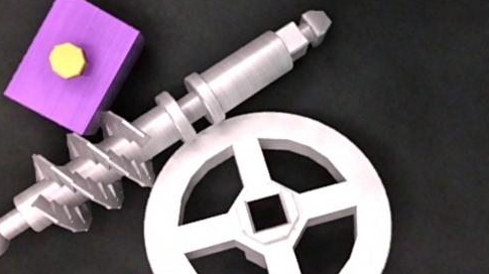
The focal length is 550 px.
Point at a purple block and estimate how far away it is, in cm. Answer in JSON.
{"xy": [73, 64], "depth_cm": 14.8}
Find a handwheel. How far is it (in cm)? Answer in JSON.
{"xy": [263, 225], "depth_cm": 17.7}
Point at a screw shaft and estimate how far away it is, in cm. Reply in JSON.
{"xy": [258, 64], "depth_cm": 16.8}
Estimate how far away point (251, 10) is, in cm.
18.2
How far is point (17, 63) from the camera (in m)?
0.173
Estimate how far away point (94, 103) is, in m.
0.156
